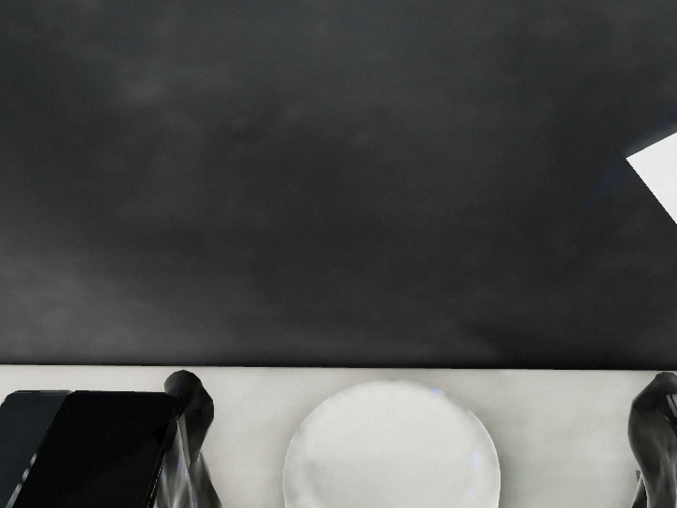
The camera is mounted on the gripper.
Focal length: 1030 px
Q: How far is the point at (567, 241) from where the picture was taken? A rough figure will do. Tell me briefly.
A: Somewhere near 10 centimeters.
Q: depth of the point at (661, 12)
A rough figure will do. Answer in a sentence.
A: Its depth is about 8 centimeters.
Q: From where the camera is, is the point at (492, 289) the more distant one compared to the point at (29, 417)? Write 1 for yes and 0 for no.
A: 1
Q: The point at (243, 15) or the point at (195, 321): which one is nearer the camera? Answer in a sentence.
A: The point at (243, 15) is closest.
